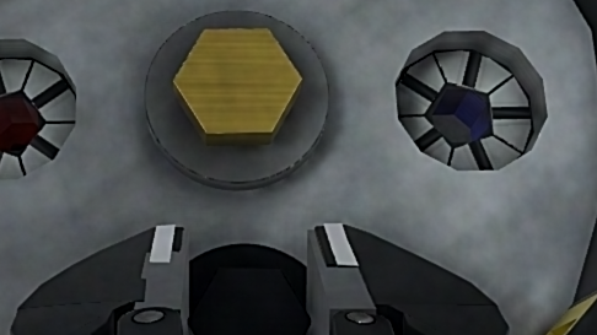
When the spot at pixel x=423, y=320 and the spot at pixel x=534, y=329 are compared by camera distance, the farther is the spot at pixel x=534, y=329.
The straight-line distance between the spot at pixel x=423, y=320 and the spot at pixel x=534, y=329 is 6.3 cm.
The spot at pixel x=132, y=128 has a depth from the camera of 19.8 cm.
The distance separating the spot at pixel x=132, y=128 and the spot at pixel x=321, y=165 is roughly 3.6 cm.
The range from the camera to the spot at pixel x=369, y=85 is 20.4 cm.
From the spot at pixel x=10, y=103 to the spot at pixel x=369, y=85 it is 7.1 cm.
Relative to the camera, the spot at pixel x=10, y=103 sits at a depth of 21.1 cm.
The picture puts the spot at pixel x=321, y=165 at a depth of 19.9 cm.
